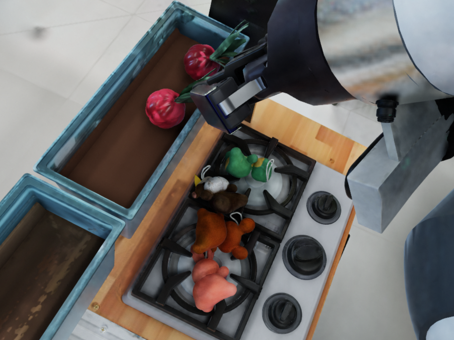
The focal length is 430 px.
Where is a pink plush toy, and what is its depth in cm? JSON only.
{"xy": [215, 291], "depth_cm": 47.4}
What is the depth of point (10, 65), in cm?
127.6
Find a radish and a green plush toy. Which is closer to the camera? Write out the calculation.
Radish: at (162, 102), depth ≈ 43.9 cm
Green plush toy: at (263, 168), depth ≈ 56.5 cm
Depths: 43.9 < 56.5
Closer: radish
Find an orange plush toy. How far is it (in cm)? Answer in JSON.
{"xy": [227, 232], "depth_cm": 51.9}
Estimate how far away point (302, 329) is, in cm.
52.6
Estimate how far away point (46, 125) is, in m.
1.215
